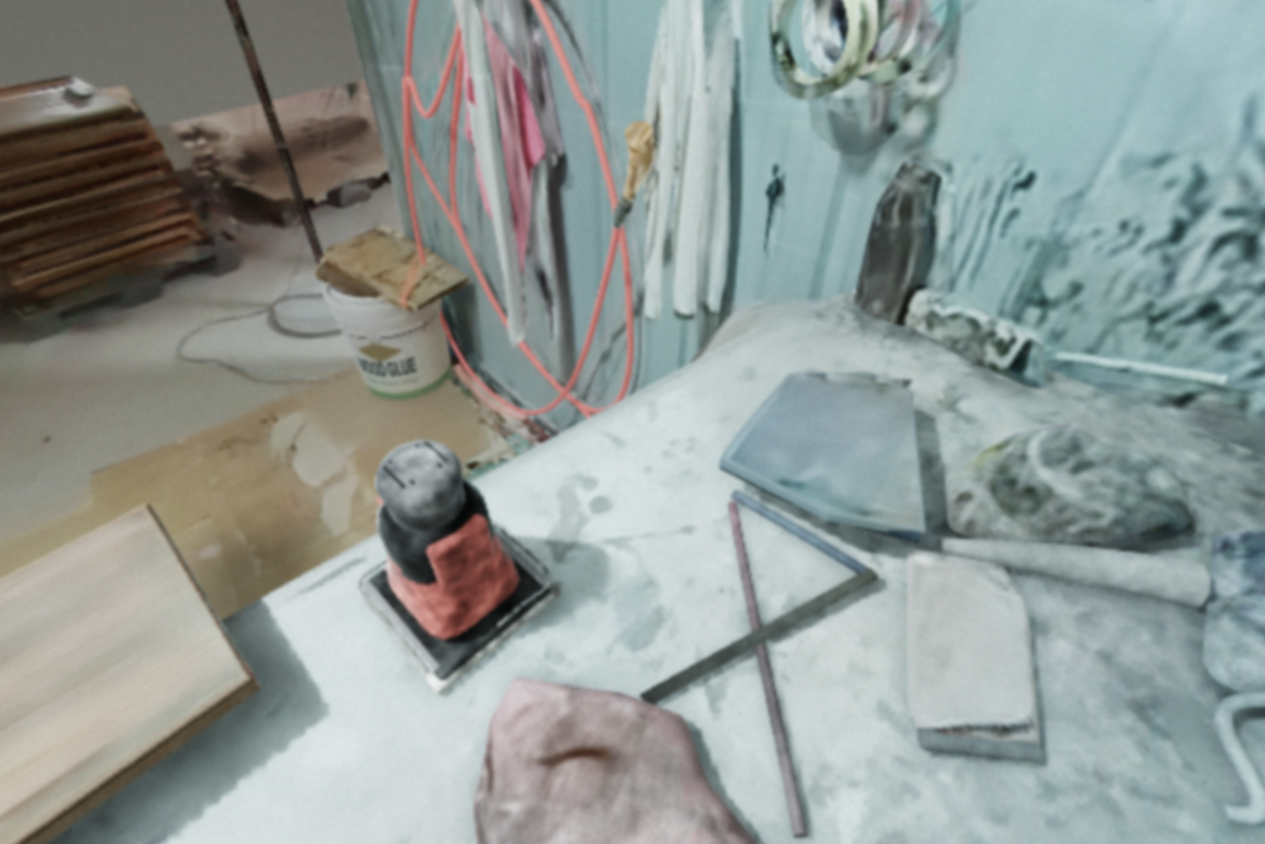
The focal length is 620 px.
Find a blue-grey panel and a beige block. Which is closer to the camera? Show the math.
Blue-grey panel: at (838, 417), depth: about 50.2 cm
Beige block: at (979, 634), depth: about 39.2 cm
Depths: 39.2 < 50.2
Closer: beige block
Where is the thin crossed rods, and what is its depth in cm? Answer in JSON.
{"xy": [756, 628], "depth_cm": 41.0}
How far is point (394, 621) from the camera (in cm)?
41.3
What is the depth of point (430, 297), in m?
1.556
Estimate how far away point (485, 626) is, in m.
0.411
